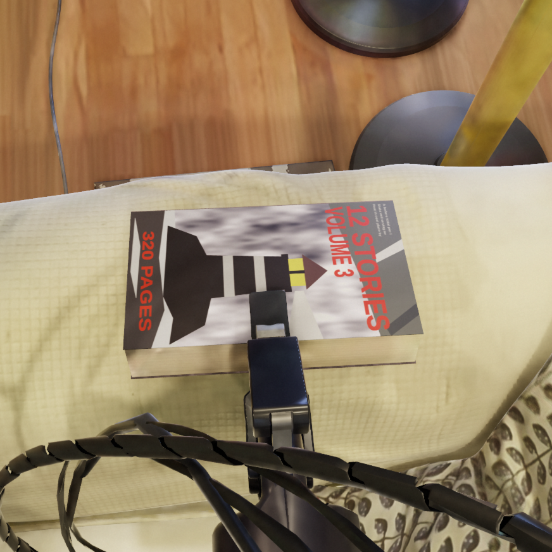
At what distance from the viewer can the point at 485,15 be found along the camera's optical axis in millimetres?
1396

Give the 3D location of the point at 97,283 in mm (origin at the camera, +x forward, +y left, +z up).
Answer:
(524, 128, -5)

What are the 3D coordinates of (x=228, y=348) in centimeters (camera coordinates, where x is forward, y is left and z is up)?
(41.5, 2.7, -4.1)

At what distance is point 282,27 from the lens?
1378mm

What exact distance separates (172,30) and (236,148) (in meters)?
0.279

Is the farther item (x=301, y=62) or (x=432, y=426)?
(x=301, y=62)

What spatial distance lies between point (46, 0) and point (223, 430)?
112.6 centimetres

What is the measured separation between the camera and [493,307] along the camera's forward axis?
0.531m

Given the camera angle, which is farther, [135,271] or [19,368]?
[19,368]

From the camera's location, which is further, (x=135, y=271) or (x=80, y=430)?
(x=80, y=430)

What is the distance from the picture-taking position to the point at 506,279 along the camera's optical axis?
1.743 feet

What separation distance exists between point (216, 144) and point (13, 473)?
101.2 centimetres

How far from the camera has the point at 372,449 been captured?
59.0cm

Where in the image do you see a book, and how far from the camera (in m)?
[357, 268], 0.441 m

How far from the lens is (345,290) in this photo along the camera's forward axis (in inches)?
17.01

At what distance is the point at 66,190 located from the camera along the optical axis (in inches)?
49.64

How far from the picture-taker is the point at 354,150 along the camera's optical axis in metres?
1.279

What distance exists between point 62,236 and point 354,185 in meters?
0.226
